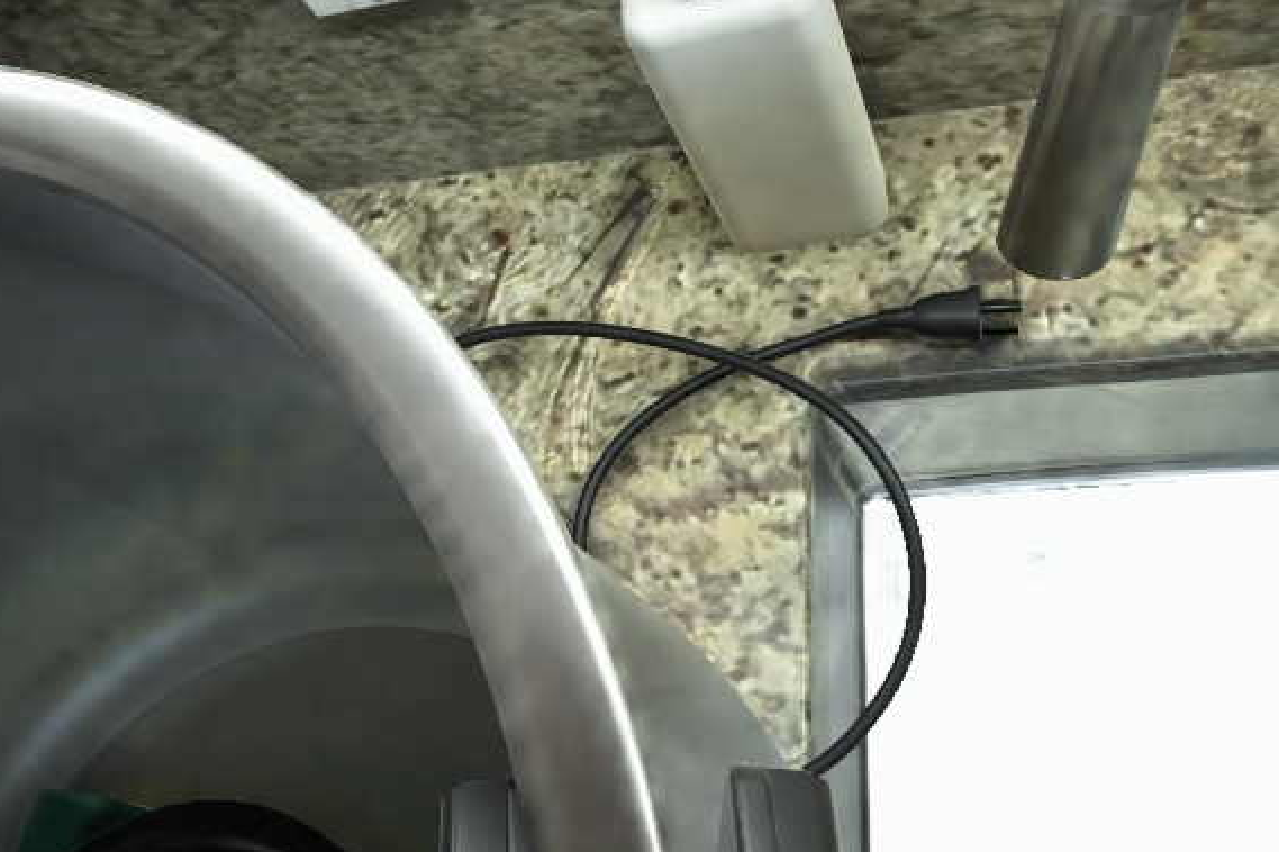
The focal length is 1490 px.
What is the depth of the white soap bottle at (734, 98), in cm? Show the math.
Actual size ≈ 7.4 cm
Opposite edges: (667, 119), (851, 64)
Apparent size = √((851 − 667)² + (119 − 64)²) = 192 px
Distance = focal length × actual size / apparent size = 1490 × 7.4 / 192 = 57.4 cm
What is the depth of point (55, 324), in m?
0.18
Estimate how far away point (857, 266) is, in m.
0.68
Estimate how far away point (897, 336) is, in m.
0.66
